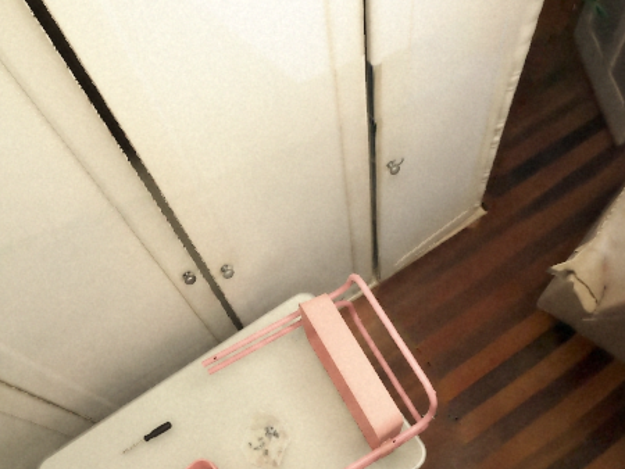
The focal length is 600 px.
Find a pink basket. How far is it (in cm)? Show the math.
Position in the image: (368, 400)
Edge pixels: (309, 299), (395, 446)
Span in the image = sqrt((395 - 309)**2 + (446 - 299)**2) = 170 px
True span ~ 41.6 cm
Depth = focal length * true span / span in the image = 600 * 41.6 / 170 = 146.8 cm
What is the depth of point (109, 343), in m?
1.640
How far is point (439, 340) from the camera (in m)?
2.451
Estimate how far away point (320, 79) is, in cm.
128.9
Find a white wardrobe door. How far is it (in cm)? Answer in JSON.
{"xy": [424, 50], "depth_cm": 140.1}
